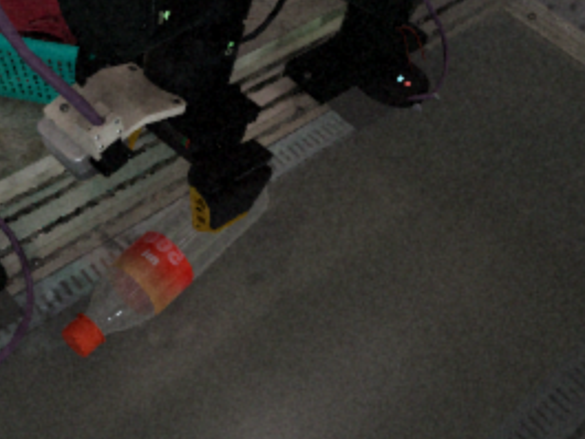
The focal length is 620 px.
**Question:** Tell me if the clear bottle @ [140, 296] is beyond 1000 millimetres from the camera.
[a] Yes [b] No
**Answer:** b

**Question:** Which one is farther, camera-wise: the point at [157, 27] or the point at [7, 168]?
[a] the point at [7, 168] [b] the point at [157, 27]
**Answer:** a

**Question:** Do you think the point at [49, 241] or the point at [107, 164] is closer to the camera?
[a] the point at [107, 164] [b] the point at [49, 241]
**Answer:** a

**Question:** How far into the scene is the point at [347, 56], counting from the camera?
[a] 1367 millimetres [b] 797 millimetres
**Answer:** b

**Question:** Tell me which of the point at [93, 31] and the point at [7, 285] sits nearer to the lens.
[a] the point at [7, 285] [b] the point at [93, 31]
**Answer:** b

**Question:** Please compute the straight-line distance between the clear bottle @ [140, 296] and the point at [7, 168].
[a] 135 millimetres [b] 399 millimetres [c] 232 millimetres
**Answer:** c

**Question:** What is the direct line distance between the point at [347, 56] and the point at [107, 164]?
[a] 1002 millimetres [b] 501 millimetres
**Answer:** b

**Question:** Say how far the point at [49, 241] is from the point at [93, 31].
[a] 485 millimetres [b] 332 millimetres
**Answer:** b

